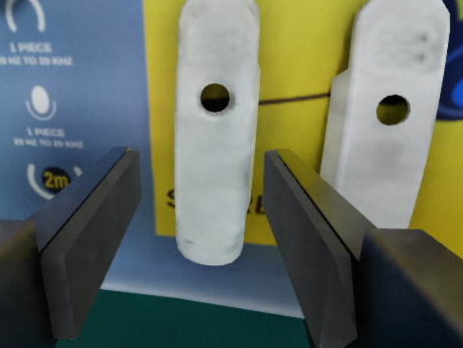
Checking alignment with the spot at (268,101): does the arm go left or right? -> Right.
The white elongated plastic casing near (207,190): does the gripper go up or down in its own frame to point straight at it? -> Down.
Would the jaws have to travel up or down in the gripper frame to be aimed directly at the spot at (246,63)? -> Up.
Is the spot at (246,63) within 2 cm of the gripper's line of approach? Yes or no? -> No.
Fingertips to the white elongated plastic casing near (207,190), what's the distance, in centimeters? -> Around 1.6 cm.
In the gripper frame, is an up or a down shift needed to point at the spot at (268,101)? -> Up.
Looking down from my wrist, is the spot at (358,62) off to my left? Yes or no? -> No.
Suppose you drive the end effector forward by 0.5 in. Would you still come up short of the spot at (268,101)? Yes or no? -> Yes.
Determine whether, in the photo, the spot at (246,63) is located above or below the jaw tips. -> Above.
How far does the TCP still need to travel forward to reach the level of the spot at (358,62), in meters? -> Around 0.011 m.
